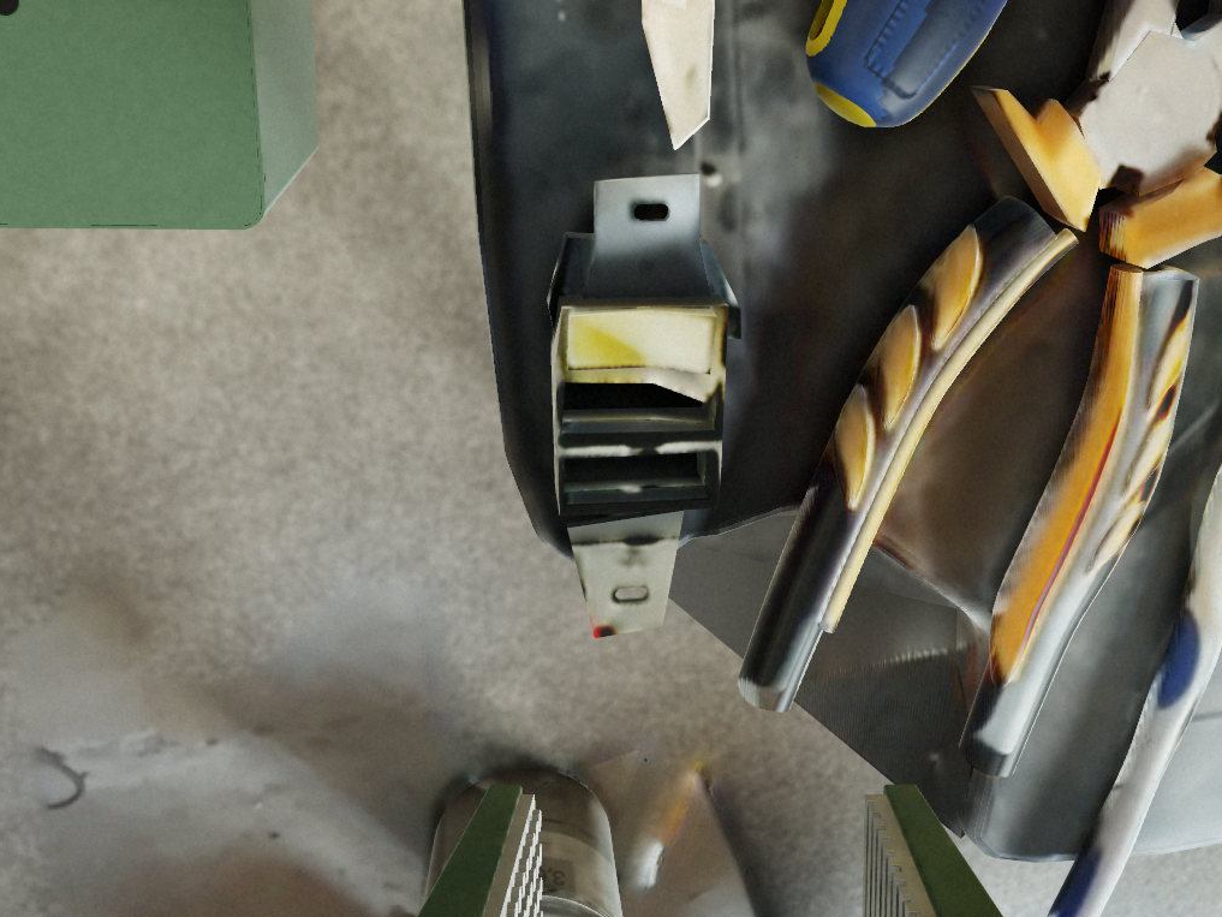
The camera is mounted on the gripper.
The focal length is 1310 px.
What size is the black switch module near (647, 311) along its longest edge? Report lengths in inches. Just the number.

3.6

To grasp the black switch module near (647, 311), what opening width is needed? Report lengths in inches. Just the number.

1.3

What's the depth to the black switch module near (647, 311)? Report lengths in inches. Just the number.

9.4

